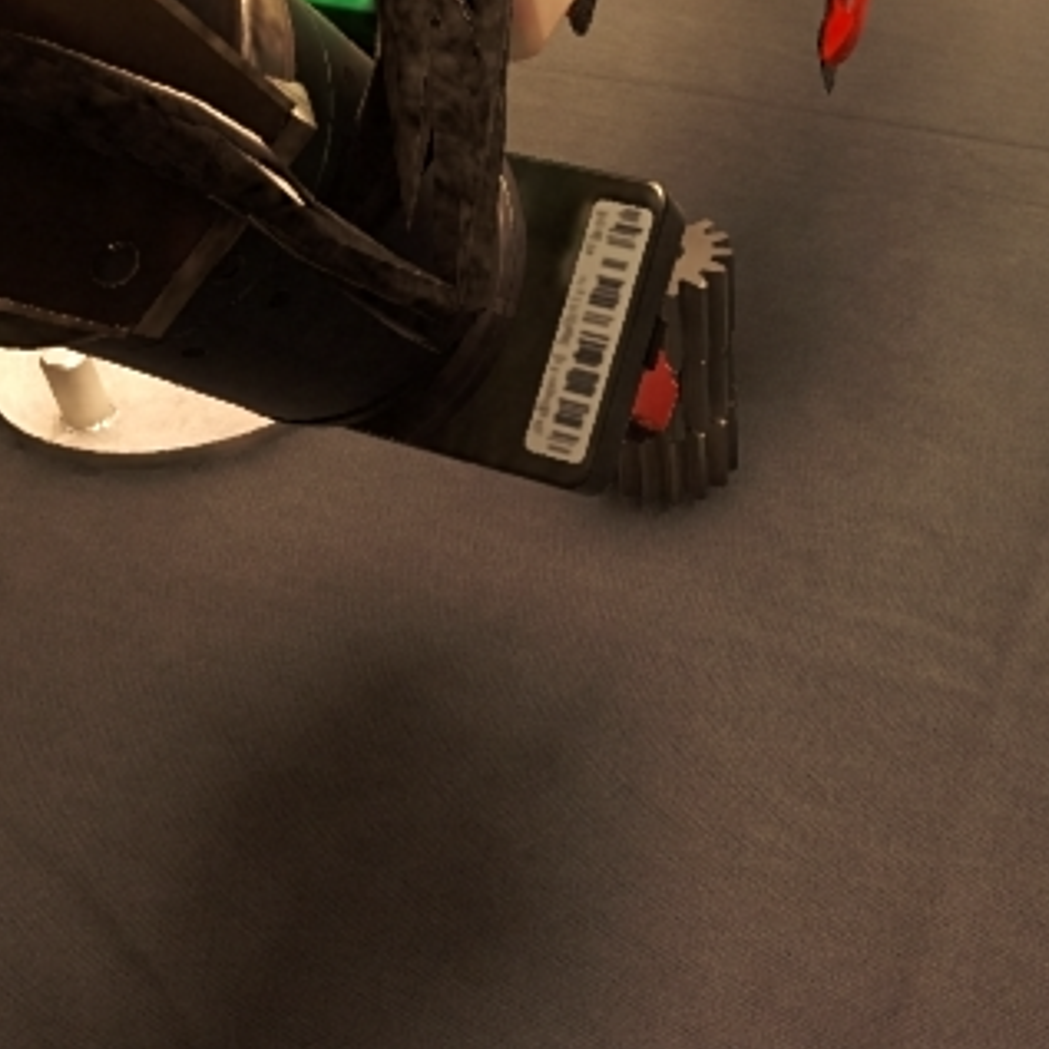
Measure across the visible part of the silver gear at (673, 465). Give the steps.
Actual span ≈ 3.9 cm
Endpoints: (619, 491), (737, 435)
Apparent span = sqrt((737 - 619)^2 + (491 - 435)^2) = 131 px
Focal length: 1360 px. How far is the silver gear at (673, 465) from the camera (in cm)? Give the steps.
Distance = focal length * actual span / apparent span = 1360 * 3.9 / 131 = 40.5 cm
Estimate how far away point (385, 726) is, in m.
0.350
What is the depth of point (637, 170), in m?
0.551
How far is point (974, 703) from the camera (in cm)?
35.0
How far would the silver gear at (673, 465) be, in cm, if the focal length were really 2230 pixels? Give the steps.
Distance = focal length * actual span / apparent span = 2230 * 3.9 / 131 = 66.4 cm
